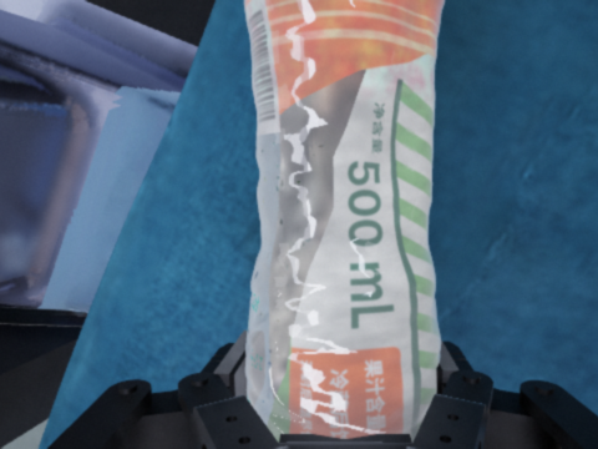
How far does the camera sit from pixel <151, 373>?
roughly 29 cm

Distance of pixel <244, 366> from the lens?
roughly 16 cm

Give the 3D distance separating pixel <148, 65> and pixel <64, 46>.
roughly 13 cm

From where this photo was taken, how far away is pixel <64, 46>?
roughly 53 cm

